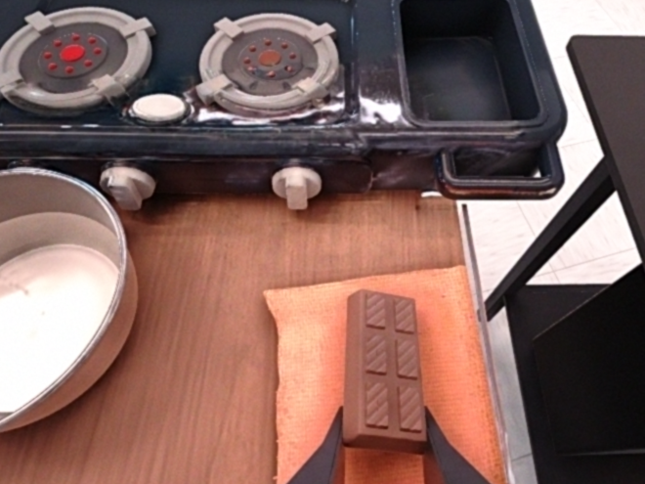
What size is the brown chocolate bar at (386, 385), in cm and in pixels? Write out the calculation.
Physical size ~ 6.6 cm
Edges: (384, 451), (389, 293)
Apparent size = sqrt((389 - 384)**2 + (451 - 293)**2) = 158 px
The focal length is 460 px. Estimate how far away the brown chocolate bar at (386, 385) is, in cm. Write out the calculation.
Distance = focal length * physical size / apparent size = 460 * 6.6 / 158 = 19.2 cm
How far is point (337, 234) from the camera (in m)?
0.266
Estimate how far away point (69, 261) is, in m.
0.249
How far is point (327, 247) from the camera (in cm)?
26.1
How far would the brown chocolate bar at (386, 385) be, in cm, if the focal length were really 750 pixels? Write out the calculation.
Distance = focal length * physical size / apparent size = 750 * 6.6 / 158 = 31.3 cm
